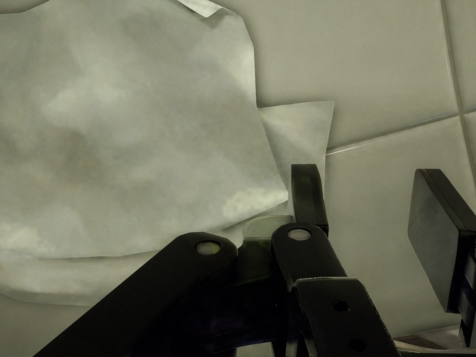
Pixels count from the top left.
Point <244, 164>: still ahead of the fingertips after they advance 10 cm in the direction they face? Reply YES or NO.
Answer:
NO
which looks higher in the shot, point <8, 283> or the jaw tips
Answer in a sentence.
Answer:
The jaw tips are higher in the shot.
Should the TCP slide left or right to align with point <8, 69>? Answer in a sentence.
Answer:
To center on point <8, 69>, the arm must translate left.
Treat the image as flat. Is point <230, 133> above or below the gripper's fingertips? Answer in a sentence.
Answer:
Point <230, 133> appears above the gripper's fingertips in the image.
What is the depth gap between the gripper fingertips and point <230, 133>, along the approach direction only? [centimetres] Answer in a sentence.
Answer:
The forward offset of point <230, 133> from the gripper's fingertips along the tool axis is 4.6 cm.
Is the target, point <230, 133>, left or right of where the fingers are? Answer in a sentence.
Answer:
To bring the tool in line with point <230, 133>, nudge it left.
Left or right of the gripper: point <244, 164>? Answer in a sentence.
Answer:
Relative to the end effector, point <244, 164> falls on the left.
